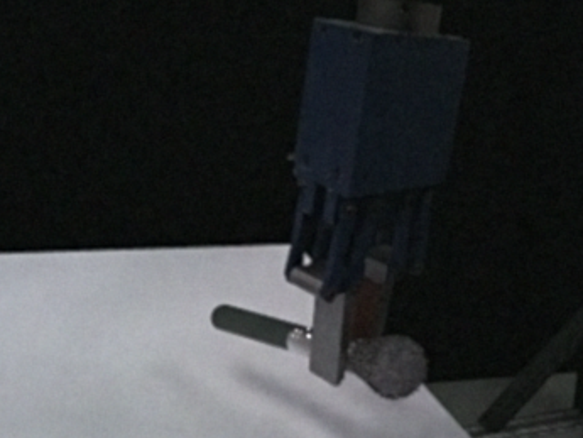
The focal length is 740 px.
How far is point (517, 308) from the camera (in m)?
2.038
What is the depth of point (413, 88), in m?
0.378
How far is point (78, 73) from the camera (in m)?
1.537
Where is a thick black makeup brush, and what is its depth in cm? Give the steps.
Pixel: (382, 367)
Edges: (346, 359), (423, 372)
Apparent size = √((423 - 346)² + (372 - 359)²) = 78 px
True size ≈ 4.4 cm
Depth = focal length · true size / apparent size = 740 · 4.4 / 78 = 41.7 cm
